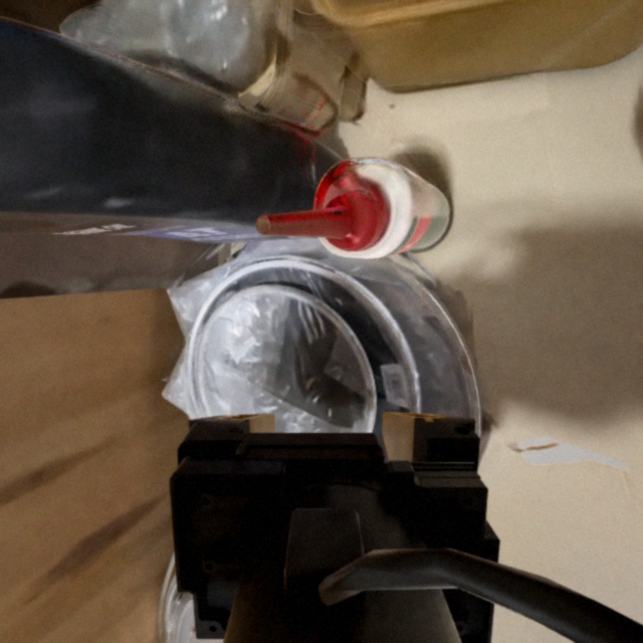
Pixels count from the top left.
Give the along-axis distance from the fingertip plane to the spot at (200, 357). 10.0 centimetres
Is the spot at (281, 276) less than 6 centimetres away from the gripper tips or not? Reply YES or NO. NO
teleop check: sideways distance from claw to the spot at (385, 355)? Right: 4.0 centimetres
Wrist camera view: which way, up or down, to aim the gripper at the spot at (385, 355)? Up
Which way is the spot at (200, 357) from the fingertips, left or right, and how far? Left: 11.3 centimetres
how far in front of the tool tip is the spot at (385, 355), along the approach 3.9 centimetres
From what the wrist cam shows, up or down to be dead-on the spot at (200, 357)? Up
